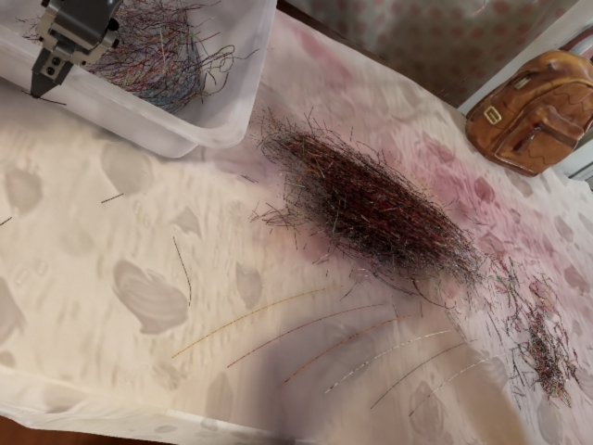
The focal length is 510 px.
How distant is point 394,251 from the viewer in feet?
2.07

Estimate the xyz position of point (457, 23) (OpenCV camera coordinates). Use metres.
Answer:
(0.314, -0.388, 0.995)

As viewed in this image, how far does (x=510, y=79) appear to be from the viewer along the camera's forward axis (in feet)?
2.93

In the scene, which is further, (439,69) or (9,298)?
(439,69)

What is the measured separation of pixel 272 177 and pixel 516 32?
26.66 inches

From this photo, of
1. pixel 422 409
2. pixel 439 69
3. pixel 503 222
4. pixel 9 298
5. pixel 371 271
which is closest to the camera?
pixel 9 298

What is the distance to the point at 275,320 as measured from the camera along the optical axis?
49.6 cm

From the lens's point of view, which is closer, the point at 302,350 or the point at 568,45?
the point at 302,350

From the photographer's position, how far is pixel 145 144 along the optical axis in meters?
0.50

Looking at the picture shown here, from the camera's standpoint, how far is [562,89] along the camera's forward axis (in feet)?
2.80

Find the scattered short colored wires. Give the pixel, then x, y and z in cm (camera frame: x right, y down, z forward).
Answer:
(532, 311), at (34.8, 13.2, 75.2)

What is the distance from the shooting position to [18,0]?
0.52 m

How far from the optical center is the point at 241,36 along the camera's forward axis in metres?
0.64

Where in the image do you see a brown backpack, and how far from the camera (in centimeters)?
[538, 111], 87.0 centimeters

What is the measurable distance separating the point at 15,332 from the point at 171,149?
0.720ft

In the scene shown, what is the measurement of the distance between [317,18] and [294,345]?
2.388 ft

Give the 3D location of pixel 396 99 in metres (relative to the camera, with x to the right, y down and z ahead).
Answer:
(0.170, -0.209, 0.868)

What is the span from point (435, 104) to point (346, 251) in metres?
0.47

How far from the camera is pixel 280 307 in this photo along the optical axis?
50.7cm
